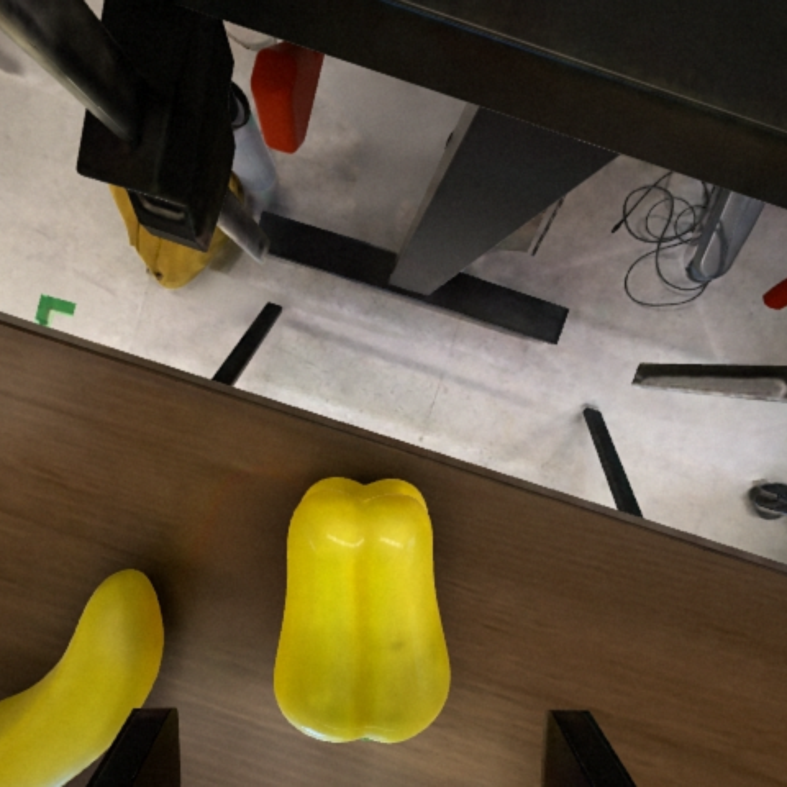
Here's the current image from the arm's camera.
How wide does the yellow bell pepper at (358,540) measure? around 3.8 cm
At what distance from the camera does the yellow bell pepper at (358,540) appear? around 9.7 cm
